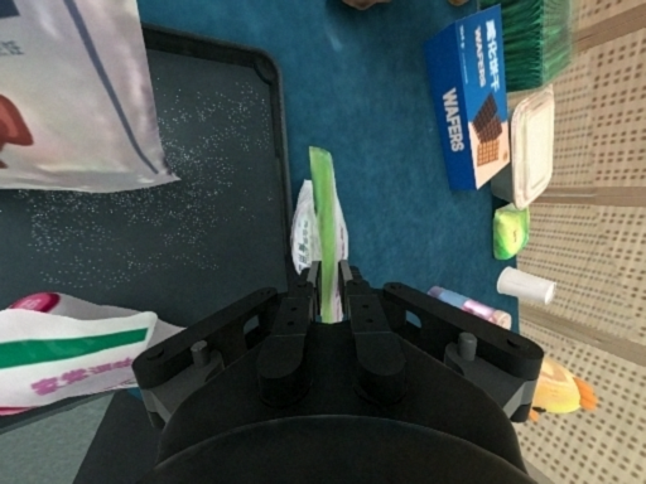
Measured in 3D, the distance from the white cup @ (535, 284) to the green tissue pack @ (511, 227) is 17cm.
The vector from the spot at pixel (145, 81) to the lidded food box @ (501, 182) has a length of 52cm.
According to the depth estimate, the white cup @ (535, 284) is 48cm from the camera.
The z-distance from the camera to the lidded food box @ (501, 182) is 40cm.
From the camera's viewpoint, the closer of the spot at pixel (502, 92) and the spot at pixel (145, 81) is the spot at pixel (145, 81).
